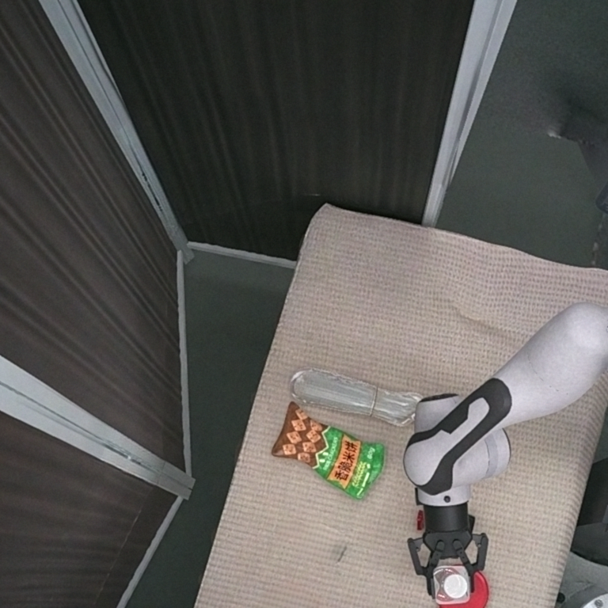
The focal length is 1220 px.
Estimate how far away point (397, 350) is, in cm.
228.7
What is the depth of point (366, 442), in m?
2.25
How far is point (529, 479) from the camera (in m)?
2.23
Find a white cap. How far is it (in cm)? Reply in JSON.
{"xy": [450, 586], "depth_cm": 194.9}
